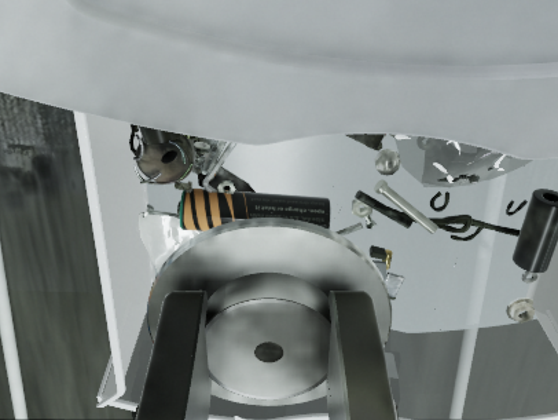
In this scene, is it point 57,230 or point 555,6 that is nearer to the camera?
point 555,6

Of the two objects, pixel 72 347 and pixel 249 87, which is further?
pixel 72 347

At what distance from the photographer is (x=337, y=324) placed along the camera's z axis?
8.9 centimetres

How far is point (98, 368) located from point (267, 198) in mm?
1568

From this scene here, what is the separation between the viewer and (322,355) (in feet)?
0.323

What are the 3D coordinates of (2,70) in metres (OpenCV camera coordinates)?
(-0.054, -0.027, 0.108)

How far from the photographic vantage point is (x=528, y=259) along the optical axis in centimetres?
19.5

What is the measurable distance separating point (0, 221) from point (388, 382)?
1.434m

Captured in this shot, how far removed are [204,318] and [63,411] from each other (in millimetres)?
1812

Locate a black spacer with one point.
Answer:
(538,229)

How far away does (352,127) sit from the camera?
11.5 centimetres

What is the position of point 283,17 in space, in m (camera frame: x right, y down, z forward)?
(0.001, -0.037, 0.105)

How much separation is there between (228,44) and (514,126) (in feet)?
0.197

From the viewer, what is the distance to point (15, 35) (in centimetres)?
10.5

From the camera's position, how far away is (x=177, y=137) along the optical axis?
0.548 ft

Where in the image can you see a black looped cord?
[469,219]

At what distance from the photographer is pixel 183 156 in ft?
0.553

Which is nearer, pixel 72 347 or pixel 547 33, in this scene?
pixel 547 33

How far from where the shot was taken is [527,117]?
114 mm

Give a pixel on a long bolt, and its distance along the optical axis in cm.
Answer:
[396,200], 18.4 cm
